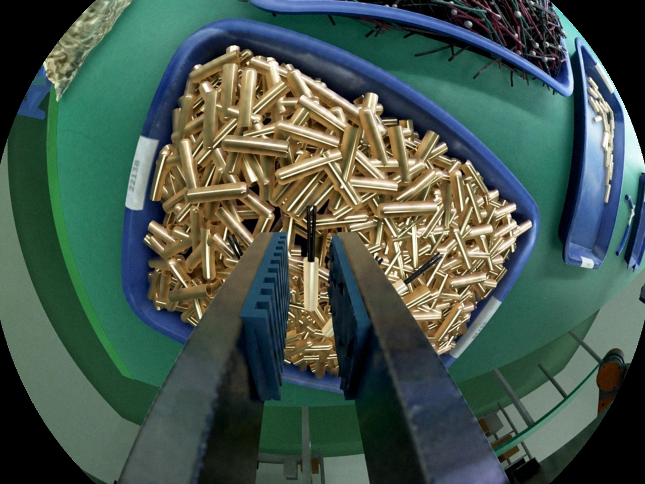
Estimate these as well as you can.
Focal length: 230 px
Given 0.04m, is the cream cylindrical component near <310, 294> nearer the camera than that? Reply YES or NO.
NO
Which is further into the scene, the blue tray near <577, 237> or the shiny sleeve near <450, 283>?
The more distant is the blue tray.
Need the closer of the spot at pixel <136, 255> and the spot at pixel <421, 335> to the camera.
The spot at pixel <421, 335> is in front.
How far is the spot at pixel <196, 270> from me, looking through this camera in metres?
Its depth is about 0.100m.
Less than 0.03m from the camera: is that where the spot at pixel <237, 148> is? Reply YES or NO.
NO
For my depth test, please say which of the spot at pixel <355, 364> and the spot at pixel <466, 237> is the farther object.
Probably the spot at pixel <466, 237>.
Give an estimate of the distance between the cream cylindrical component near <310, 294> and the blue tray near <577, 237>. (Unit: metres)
I get 0.270m.
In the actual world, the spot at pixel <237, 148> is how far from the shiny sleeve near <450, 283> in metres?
0.103m
